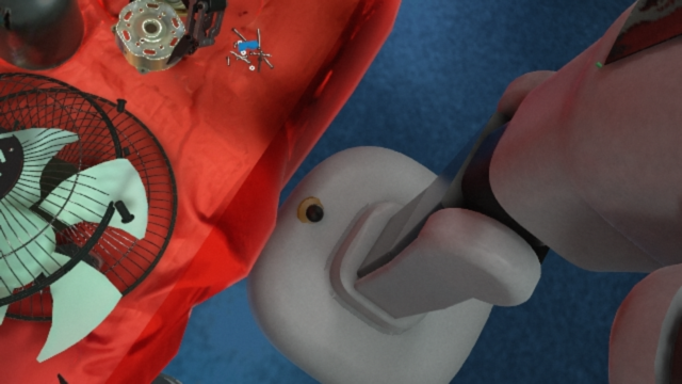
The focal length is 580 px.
Operator: Would you say pixel column 456, row 360 is behind the black fan grille at column 11, row 162, depth-wise, from the camera's view?
Robot: Yes
Operator: How far into the scene is the mint green fan blade at column 92, row 297, counting from the camera (centimetres)? Use a full sentence.
Robot: The mint green fan blade at column 92, row 297 is at a depth of 58 centimetres.
Operator: Would you say the metal motor housing at column 152, row 37 lies more than 100 centimetres from where the camera is?
Robot: No
Operator: Can you tell how much farther the camera is from pixel column 313, row 232 than from pixel column 26, row 19 (centimetres)? Use a full sentence.
Robot: The camera's distance to pixel column 313, row 232 is greater than its distance to pixel column 26, row 19 by 67 centimetres.
Operator: Which is the closer of the two, pixel column 329, row 205 or pixel column 542, row 155? Use a full sentence.
Robot: Comparing how far pixel column 329, row 205 and pixel column 542, row 155 are from the camera, the nearer is pixel column 542, row 155.
Operator: Let me know whether pixel column 413, row 174 is farther from the camera than 64 centimetres.
Robot: Yes
Operator: Could you work out the distance between the metal motor housing at column 152, row 37 and the black fan grille at column 11, row 162 (centimetres)? Use a full sentence.
Robot: The metal motor housing at column 152, row 37 and the black fan grille at column 11, row 162 are 21 centimetres apart.
Operator: Could you estimate how far pixel column 398, row 166 is from the camera (centimetres)? Use a full sentence.
Robot: From the viewpoint of this photo, pixel column 398, row 166 is 137 centimetres away.
